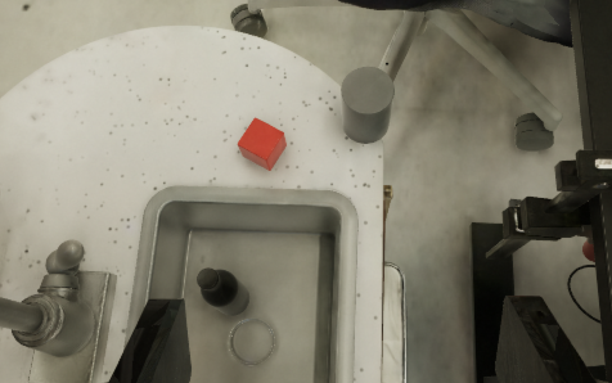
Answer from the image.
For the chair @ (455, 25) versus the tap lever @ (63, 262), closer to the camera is the tap lever.
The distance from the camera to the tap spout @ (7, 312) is 37.5 cm.
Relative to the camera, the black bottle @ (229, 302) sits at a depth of 49.3 cm.
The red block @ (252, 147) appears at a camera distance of 50.1 cm.
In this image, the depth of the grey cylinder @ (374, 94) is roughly 47.3 cm.
